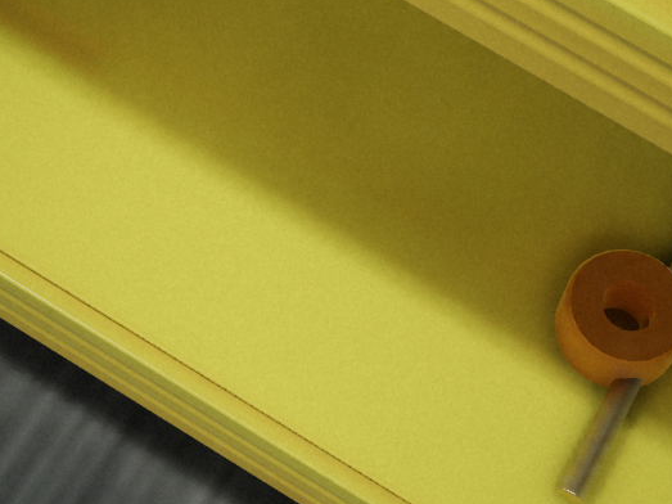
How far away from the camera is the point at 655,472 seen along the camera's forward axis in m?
0.931

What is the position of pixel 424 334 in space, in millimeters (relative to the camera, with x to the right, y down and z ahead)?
(37, 34, 947)

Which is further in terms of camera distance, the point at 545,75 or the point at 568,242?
the point at 568,242

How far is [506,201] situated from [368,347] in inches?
3.58

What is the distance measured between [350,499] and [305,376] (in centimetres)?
5.3

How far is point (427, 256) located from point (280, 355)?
77mm

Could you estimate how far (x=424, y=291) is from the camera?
955mm

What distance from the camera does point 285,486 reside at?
95.6 centimetres

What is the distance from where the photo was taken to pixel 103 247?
3.120 feet

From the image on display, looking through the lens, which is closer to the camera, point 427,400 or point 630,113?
point 630,113

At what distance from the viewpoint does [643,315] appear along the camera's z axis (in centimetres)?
94.8

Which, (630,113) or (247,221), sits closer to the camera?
(630,113)

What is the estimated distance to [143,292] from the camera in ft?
3.098

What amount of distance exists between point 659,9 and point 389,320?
0.420 m

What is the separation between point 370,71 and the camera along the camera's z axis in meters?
0.996

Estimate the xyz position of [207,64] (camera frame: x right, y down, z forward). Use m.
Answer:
(-0.055, -0.081, 0.990)

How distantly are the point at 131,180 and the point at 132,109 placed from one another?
0.033 metres

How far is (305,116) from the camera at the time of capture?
0.984 metres

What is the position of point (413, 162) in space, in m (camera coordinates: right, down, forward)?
(0.033, -0.038, 0.979)

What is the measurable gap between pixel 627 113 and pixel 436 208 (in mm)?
396

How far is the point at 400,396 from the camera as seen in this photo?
0.935 metres
